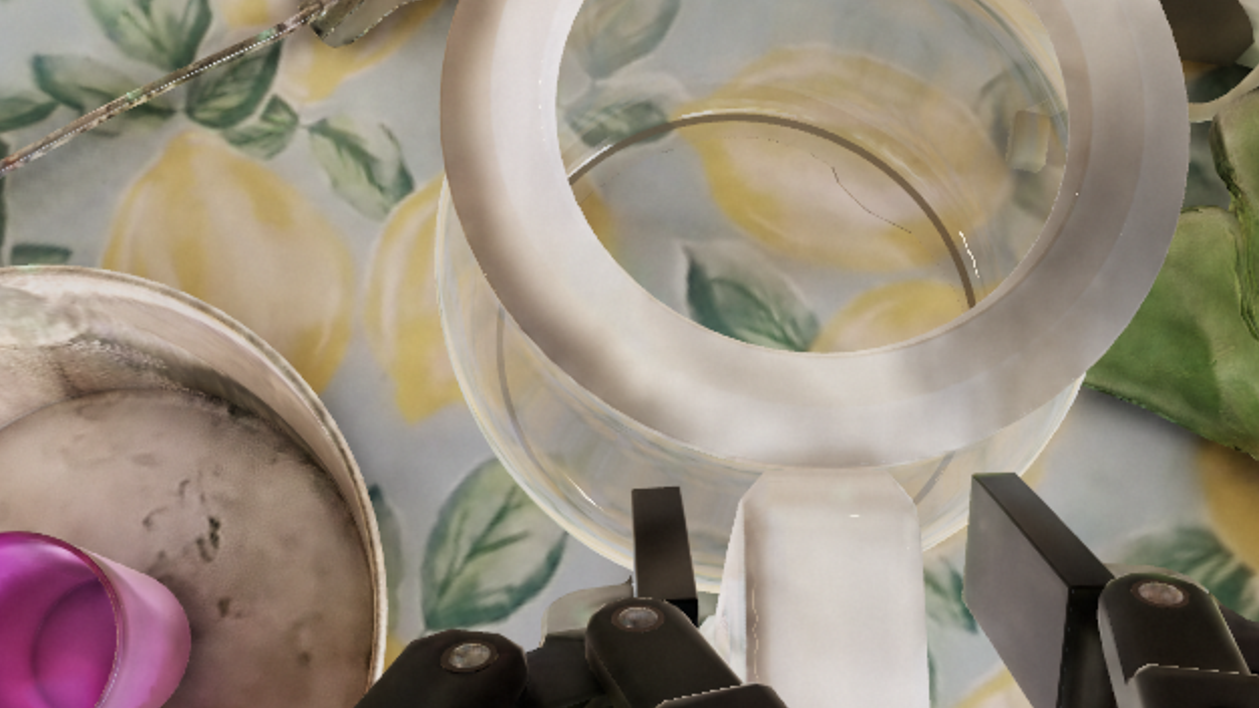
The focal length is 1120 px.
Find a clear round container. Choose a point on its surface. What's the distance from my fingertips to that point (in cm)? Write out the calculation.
Where the fingertips would meet: at (824, 532), depth ~ 17.2 cm
Clear round container: at (1040, 161), depth ~ 26.1 cm
Forward = object depth - fingertip depth = 26.1 - 17.2 = 8.9 cm
Right of the fingertips ~ 6.6 cm
Down from the fingertips ~ -7.7 cm
Total distance = sqrt(forward**2 + right**2 + down**2) = sqrt(8.9**2 + 6.6**2 + (-7.7)**2) = 13.5 cm
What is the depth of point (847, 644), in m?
0.152
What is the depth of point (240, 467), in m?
0.297
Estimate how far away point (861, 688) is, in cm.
15.1
